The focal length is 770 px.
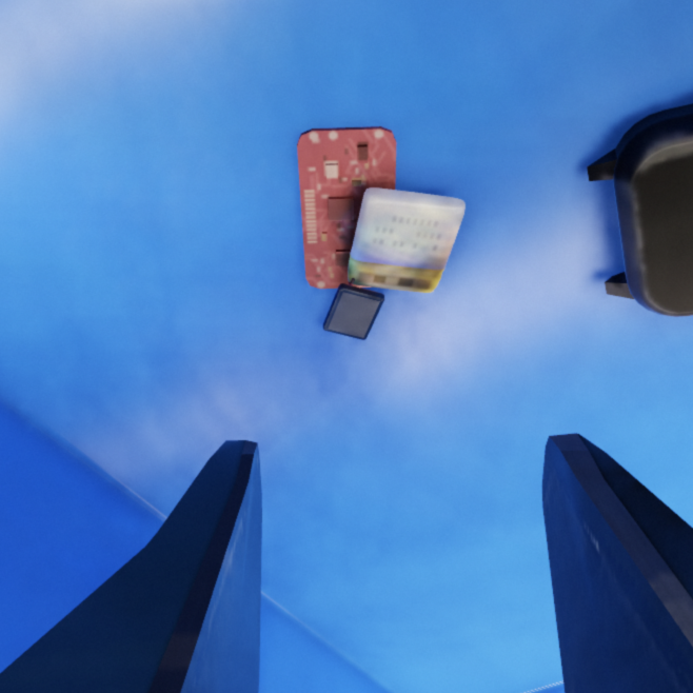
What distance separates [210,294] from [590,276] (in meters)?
0.07

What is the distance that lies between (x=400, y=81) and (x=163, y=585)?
8.2cm

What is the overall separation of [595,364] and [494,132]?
0.06 m

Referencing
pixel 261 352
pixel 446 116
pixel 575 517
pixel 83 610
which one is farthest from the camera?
pixel 261 352

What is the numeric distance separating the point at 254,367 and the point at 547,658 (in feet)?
0.47

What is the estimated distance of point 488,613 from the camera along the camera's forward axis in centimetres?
21.7

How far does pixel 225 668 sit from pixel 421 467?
10.1 cm

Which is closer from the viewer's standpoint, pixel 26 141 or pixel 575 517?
pixel 575 517

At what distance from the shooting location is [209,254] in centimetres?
13.8

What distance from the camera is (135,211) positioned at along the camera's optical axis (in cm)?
13.2

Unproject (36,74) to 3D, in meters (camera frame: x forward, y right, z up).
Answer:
(0.116, -0.047, 0.041)

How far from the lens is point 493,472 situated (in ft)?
0.58

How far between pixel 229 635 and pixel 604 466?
0.164 feet

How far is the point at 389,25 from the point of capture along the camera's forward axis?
0.368 ft

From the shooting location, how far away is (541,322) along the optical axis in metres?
0.15

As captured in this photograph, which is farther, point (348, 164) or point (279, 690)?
point (279, 690)

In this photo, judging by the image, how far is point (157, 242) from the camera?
13.6 cm

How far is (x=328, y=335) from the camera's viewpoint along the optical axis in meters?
0.15

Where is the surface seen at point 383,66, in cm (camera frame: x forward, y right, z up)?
(11.6, 0.6, 4.2)

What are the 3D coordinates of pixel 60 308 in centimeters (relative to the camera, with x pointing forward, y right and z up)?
(14.5, -5.4, 0.7)

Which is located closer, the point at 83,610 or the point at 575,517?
the point at 83,610

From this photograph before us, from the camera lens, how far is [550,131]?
12.3 cm

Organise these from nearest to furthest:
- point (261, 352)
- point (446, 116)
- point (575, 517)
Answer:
1. point (575, 517)
2. point (446, 116)
3. point (261, 352)
